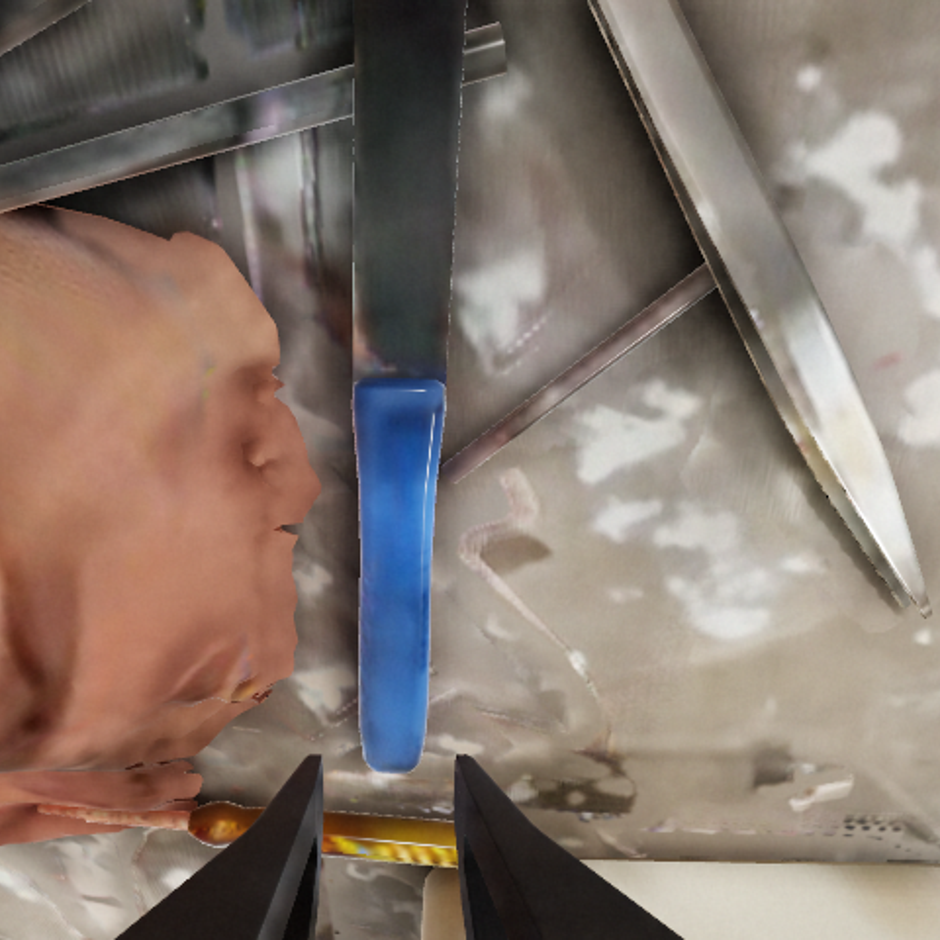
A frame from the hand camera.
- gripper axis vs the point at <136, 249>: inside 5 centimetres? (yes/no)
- no
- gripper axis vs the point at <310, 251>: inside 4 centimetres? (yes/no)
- no
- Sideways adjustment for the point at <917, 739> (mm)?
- right 124 millimetres
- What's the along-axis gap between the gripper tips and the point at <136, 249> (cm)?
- around 0.7 centimetres
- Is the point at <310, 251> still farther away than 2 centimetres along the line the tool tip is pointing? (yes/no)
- no
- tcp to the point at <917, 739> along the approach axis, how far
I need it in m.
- around 0.021 metres
